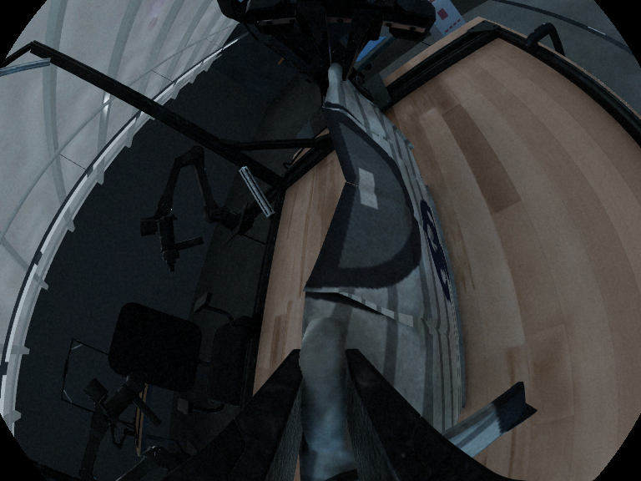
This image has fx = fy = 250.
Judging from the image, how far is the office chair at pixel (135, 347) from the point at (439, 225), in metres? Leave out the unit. 1.56
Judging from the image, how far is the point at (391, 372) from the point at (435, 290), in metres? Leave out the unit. 0.08
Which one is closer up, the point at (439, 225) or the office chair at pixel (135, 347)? point at (439, 225)
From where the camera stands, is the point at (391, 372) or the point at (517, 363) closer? point at (391, 372)
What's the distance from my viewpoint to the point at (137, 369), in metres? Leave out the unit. 1.01
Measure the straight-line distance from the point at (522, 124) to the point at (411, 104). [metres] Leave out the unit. 0.27
